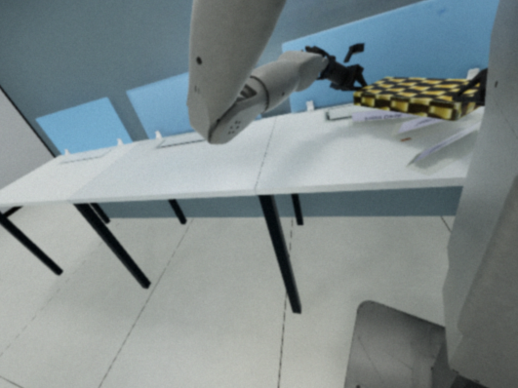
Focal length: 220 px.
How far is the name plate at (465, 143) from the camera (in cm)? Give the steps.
Actual size ≈ 5.7 cm
Opposite edges: (442, 140), (453, 161)
Apparent size = sqrt((453 - 442)^2 + (161 - 140)^2) = 24 px
Depth = focal length * actual size / apparent size = 220 * 5.7 / 24 = 52.2 cm
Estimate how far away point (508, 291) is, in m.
0.243
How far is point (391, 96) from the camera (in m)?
0.635
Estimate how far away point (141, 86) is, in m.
1.257
